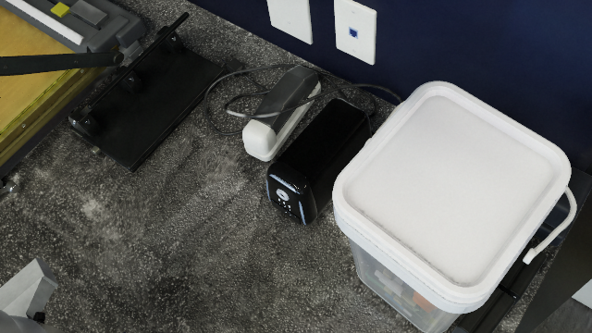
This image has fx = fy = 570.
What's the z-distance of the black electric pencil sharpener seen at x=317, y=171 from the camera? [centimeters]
76.8
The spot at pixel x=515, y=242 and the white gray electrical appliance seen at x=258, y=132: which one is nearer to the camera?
spot at pixel x=515, y=242
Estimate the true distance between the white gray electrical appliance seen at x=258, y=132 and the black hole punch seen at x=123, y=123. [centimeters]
24.7
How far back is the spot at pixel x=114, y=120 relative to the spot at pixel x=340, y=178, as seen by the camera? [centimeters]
35.5
